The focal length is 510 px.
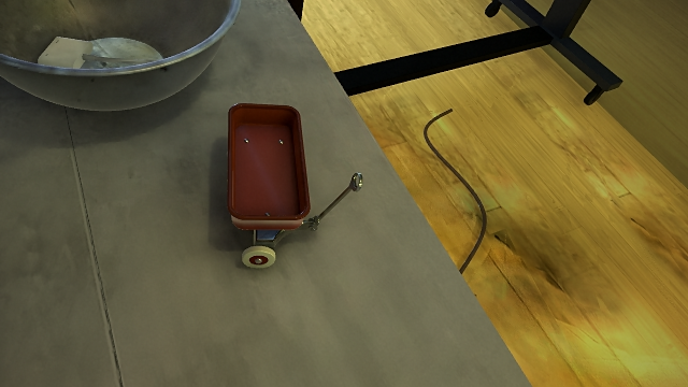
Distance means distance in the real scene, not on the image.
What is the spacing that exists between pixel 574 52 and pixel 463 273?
100.9 centimetres

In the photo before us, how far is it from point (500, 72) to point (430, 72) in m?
0.405

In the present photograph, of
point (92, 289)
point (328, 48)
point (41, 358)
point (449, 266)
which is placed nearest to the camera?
point (41, 358)

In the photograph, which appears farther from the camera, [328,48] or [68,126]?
[328,48]

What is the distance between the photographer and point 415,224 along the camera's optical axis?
1.231 feet

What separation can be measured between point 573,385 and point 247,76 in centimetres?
106.9

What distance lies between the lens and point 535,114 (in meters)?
1.741

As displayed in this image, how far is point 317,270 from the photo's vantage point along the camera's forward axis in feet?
1.101

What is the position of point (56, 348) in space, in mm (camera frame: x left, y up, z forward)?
(156, -84, 275)

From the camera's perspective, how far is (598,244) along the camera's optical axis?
1424 millimetres

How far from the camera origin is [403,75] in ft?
5.026

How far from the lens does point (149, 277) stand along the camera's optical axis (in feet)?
1.018

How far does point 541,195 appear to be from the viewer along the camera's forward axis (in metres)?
1.503

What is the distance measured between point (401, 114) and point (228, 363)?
4.553 ft

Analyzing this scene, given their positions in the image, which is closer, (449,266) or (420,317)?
(420,317)

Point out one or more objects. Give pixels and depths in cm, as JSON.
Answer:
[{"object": "red toy wagon", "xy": [259, 153], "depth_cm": 35.5}]

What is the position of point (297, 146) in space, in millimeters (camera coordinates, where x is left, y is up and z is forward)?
(32, 32, 350)

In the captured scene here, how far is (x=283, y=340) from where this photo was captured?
0.302m
